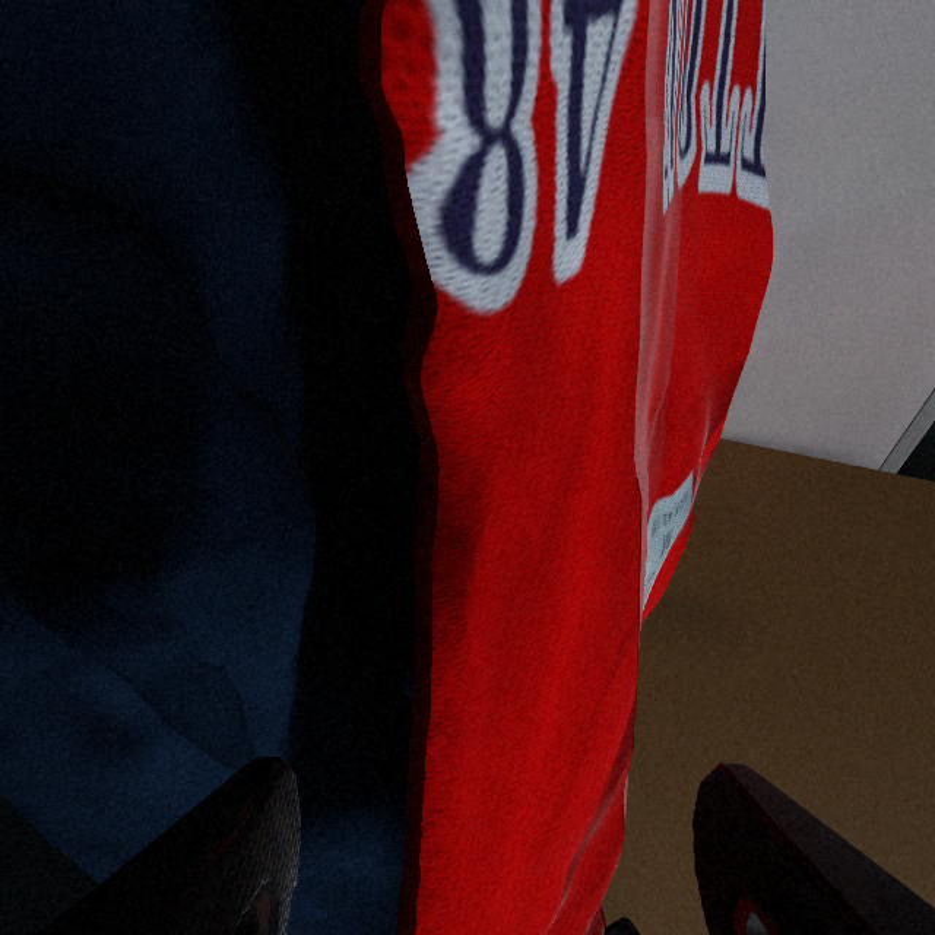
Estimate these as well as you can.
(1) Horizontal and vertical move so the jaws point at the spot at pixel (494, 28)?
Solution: left 1 mm / up 79 mm
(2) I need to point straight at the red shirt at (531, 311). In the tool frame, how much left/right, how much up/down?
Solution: right 4 mm / up 48 mm
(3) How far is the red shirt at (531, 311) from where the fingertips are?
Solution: roughly 60 mm
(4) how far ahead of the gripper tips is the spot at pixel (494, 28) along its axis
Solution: roughly 28 mm
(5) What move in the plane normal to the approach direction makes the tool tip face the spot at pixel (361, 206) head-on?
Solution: left 24 mm / up 57 mm
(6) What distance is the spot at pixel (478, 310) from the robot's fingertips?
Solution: roughly 58 mm
